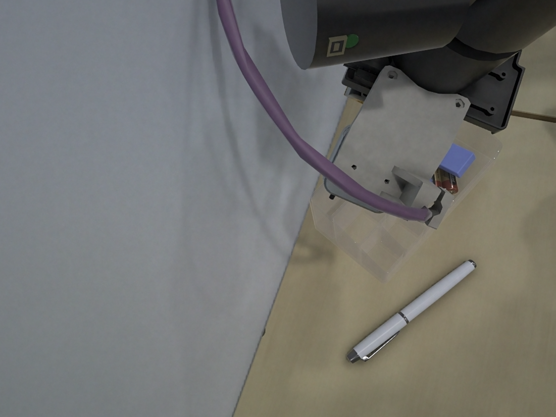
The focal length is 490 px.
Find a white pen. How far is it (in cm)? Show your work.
Position in the image: (426, 300)
Edges: (405, 315), (474, 262)
Apparent span = √((474 − 405)² + (315 − 262)²) = 87 px
Actual span ≈ 7.9 cm
Distance from the camera = focal length × actual span / apparent span = 490 × 7.9 / 87 = 44.5 cm
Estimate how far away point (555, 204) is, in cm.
45.4
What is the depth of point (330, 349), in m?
0.438
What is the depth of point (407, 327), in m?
0.433
